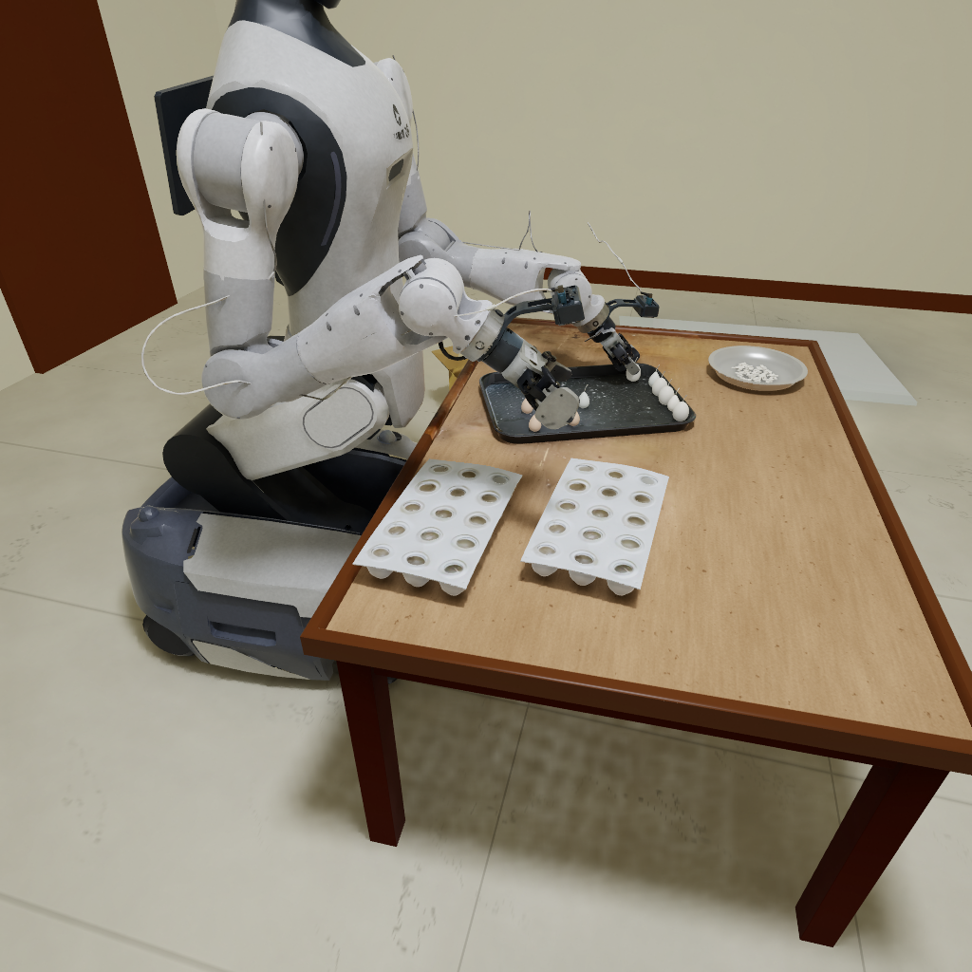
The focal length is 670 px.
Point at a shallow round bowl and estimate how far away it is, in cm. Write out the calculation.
Position in the image: (786, 367)
Edge pixels: (709, 362), (806, 374)
Span in pixels = sqrt((806 - 709)^2 + (374 - 362)^2) = 98 px
Actual span: about 20.5 cm
Depth = focal length * actual span / span in pixels = 670 * 20.5 / 98 = 140.2 cm
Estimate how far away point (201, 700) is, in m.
1.444
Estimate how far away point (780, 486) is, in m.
1.164
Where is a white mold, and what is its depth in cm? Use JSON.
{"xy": [431, 506], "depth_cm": 103.8}
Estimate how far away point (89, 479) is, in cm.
214.8
